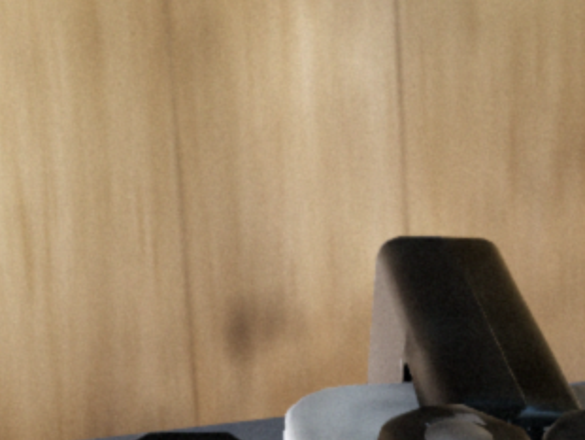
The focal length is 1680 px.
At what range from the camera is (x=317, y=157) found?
1009mm

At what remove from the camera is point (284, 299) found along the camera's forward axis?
3.368 ft

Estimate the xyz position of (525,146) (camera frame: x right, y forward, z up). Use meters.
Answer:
(0.141, 1.034, 0.045)

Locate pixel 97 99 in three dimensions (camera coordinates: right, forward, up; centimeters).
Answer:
(-11.4, 97.3, 7.0)

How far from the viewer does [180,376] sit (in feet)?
3.363

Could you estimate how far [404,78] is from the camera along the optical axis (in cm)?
100.8

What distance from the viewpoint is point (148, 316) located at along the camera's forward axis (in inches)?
39.83

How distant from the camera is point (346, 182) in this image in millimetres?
1017

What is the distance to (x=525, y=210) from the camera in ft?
3.427

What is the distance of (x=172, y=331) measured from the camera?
101.7 cm

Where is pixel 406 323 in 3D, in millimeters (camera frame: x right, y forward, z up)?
(10, 150, -9)

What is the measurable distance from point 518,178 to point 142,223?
23.1 centimetres

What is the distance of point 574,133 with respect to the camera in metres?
1.039
